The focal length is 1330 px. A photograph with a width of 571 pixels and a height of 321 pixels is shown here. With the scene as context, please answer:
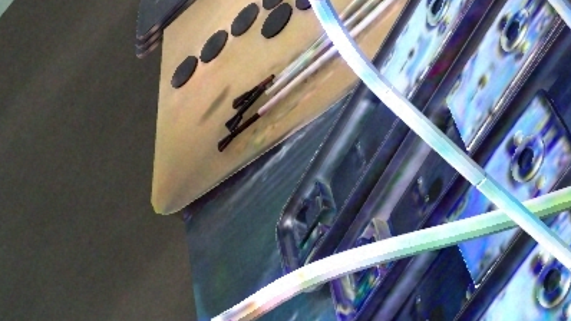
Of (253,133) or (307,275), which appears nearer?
(307,275)

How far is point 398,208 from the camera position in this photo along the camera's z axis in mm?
739

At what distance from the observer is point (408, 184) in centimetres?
73.8

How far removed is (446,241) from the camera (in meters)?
0.495

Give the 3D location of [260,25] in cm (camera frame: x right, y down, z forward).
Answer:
(-1.9, -10.5, 103.4)

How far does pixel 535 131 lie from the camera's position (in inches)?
23.88

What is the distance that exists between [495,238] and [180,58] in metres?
0.553

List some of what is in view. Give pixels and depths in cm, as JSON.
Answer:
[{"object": "thin sticks", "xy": [228, 123], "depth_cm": 97.1}]

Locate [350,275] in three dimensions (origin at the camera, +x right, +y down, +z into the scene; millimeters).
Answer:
(37, 65, 747)

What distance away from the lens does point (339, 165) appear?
81.1cm

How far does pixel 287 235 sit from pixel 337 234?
0.074 m

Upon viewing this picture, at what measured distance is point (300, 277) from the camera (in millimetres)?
492

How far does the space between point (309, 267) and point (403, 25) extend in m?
0.307

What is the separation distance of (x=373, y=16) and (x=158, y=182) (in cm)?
22.8

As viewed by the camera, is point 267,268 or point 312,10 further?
point 312,10

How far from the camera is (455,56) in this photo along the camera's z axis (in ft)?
2.310

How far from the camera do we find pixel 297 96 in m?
0.933

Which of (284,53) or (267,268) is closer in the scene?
(267,268)
